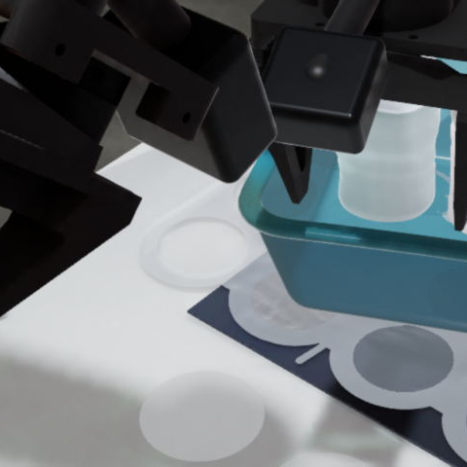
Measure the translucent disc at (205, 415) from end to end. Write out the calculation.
True size ≈ 6.2 cm
Edge pixels: (140, 415), (264, 415)
Size in the image = 264 - 140 = 124 px
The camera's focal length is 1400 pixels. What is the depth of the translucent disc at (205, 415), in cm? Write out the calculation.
Depth = focal length · true size / size in the image = 1400 · 6.2 / 124 = 70.0 cm
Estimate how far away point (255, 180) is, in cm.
71.0
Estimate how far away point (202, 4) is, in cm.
248.9
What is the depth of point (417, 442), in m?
0.68
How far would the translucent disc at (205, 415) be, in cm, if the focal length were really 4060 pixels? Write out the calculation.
Depth = focal length · true size / size in the image = 4060 · 6.2 / 124 = 203.0 cm
